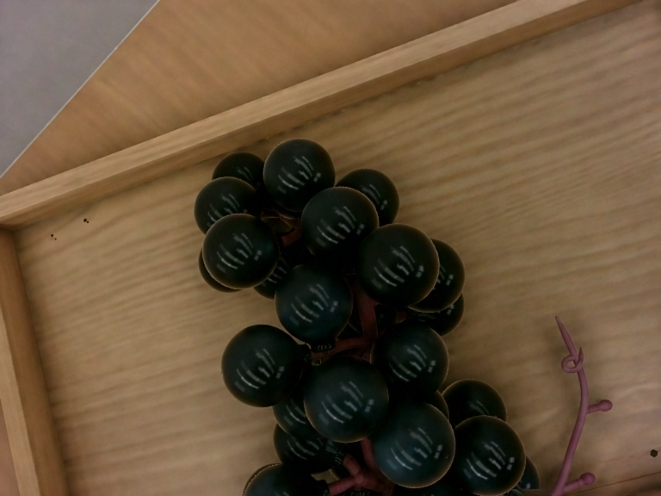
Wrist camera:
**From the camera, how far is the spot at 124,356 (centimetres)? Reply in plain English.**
The spot at 124,356 is at a depth of 22.7 cm.

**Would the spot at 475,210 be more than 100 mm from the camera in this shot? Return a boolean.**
true

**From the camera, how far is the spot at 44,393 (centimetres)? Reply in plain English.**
The spot at 44,393 is at a depth of 22.9 cm.

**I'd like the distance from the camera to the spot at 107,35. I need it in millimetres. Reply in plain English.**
The distance between the lens and the spot at 107,35 is 245 mm.

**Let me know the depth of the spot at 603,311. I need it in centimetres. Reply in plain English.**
From the lens, the spot at 603,311 is about 19.6 cm away.

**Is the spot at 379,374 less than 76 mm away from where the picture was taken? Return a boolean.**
false

